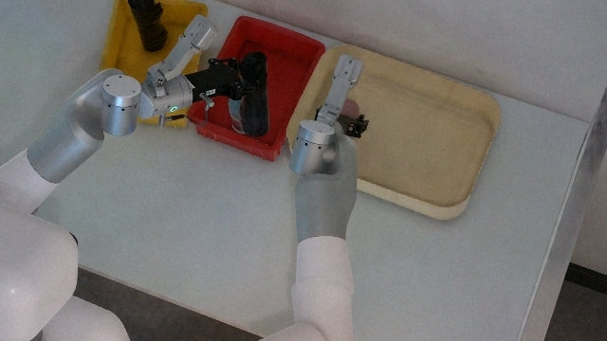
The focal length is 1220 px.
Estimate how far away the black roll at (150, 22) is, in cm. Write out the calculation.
True size ≈ 4.6 cm
Edge pixels: (137, 27), (161, 19)
Size in pixels = sqrt((161 - 137)^2 + (27 - 19)^2) = 25 px
Depth = focal length * true size / size in pixels = 1220 * 4.6 / 25 = 224.5 cm
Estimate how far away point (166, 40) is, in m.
2.36
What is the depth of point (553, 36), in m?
2.08
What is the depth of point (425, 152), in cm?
226.0
